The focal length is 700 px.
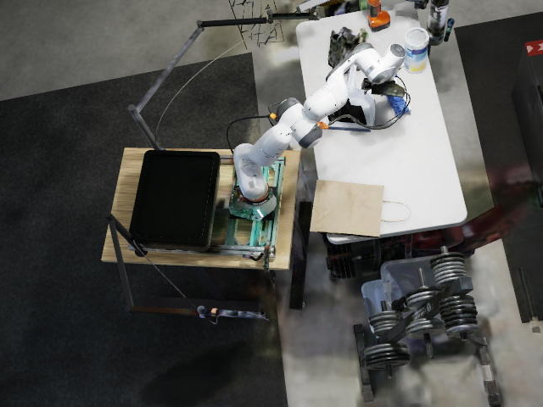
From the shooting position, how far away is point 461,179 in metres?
3.998

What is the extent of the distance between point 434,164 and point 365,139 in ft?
1.097

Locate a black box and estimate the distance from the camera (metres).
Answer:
[170,223], 3.145 metres

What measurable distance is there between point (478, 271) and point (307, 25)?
1.587 m

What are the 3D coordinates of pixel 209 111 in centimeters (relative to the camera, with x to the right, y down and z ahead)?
(-40.0, -59.0, 445.5)

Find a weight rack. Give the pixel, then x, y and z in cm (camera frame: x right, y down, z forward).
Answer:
[456, 289], at (69.4, 32.4, 263.5)

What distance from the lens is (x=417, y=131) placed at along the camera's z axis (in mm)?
3191

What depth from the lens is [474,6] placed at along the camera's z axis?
4471mm

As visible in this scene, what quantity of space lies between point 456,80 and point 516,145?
1.827 feet

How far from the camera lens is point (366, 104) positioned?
328.7cm

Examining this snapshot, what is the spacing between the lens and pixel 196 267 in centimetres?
332.3

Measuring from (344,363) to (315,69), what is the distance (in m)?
1.532

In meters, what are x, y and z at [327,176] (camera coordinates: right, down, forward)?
(0.252, -0.121, 3.168)

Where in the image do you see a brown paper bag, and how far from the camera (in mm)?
(338, 204), 3086 mm

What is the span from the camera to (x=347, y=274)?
371.5 cm

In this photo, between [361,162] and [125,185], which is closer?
[361,162]

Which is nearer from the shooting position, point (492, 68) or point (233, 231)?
point (233, 231)

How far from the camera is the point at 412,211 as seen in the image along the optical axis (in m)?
3.033

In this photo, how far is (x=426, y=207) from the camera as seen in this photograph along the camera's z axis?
303.1 centimetres

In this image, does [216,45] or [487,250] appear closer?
[487,250]
